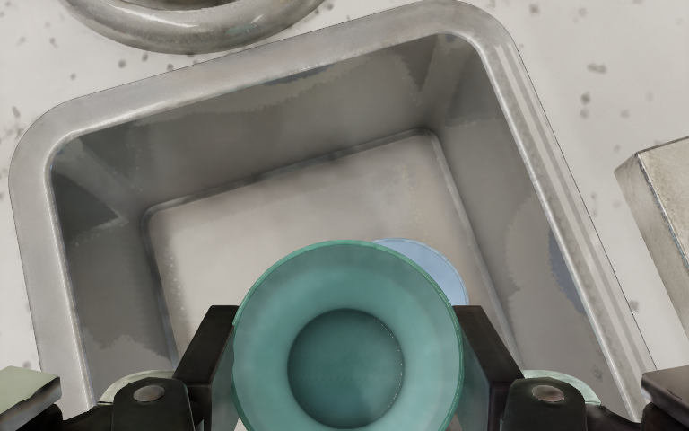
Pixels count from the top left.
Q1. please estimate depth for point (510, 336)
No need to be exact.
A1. 26 centimetres, roughly.

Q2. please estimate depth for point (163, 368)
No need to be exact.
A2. 25 centimetres, roughly.

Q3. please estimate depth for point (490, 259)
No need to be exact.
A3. 27 centimetres, roughly.

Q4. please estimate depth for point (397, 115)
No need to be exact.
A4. 27 centimetres, roughly.

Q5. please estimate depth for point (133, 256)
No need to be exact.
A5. 26 centimetres, roughly.

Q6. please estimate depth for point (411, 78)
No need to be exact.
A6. 25 centimetres, roughly.

